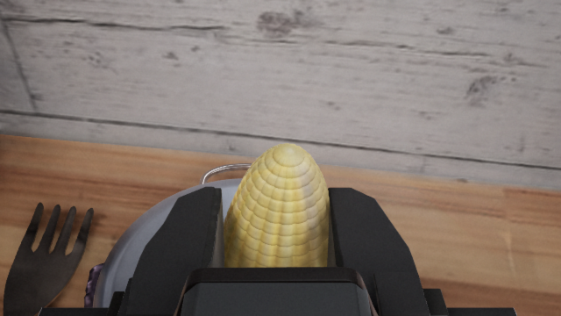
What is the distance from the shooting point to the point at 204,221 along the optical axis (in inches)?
6.00

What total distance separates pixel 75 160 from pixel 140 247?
0.307ft

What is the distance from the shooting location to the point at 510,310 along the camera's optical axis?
0.138 metres

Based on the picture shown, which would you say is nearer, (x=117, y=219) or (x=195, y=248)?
(x=195, y=248)

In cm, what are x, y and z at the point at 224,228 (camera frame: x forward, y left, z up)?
(17.4, 1.5, -1.9)

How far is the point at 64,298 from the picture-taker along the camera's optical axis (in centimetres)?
23.6

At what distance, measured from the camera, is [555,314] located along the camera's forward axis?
0.232m

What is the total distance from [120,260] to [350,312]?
0.395ft

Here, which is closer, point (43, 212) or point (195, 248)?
point (195, 248)

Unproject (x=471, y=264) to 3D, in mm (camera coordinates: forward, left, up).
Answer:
(246, -71, -40)

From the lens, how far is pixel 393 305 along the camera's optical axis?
0.413ft

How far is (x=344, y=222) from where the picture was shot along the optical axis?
153mm

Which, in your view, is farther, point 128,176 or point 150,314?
point 128,176

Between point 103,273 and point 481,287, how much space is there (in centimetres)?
13.4

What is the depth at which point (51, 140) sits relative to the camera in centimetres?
28.8

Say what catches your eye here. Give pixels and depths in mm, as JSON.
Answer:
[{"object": "fork", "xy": [53, 272], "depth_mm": 241}]

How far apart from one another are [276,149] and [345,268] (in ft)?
0.189

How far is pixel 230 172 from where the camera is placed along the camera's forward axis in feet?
0.905
